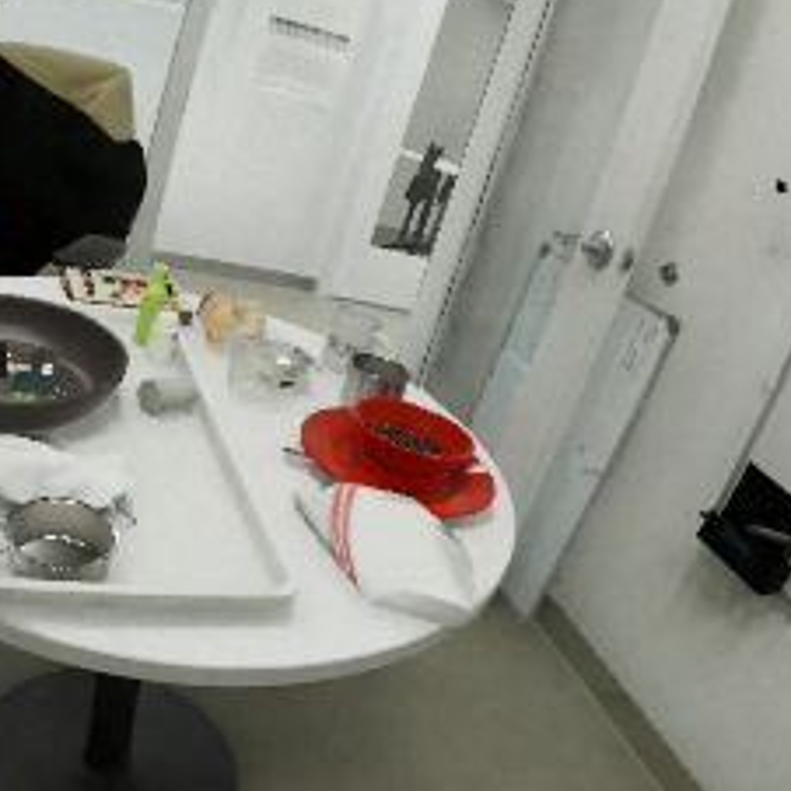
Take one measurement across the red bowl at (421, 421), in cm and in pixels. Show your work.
True size ~ 14.0 cm
Opposite edges: (354, 414), (456, 465)
Size in pixels = sqrt((456 - 354)**2 + (465 - 414)**2) = 114 px
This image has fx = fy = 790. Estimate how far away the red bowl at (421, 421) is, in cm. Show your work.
Distance = focal length * true size / size in pixels = 790 * 14.0 / 114 = 97.0 cm
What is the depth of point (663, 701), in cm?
162.3
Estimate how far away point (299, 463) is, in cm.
93.4
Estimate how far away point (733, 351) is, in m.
1.560
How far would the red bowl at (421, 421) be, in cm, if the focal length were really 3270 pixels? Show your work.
Distance = focal length * true size / size in pixels = 3270 * 14.0 / 114 = 401.6 cm
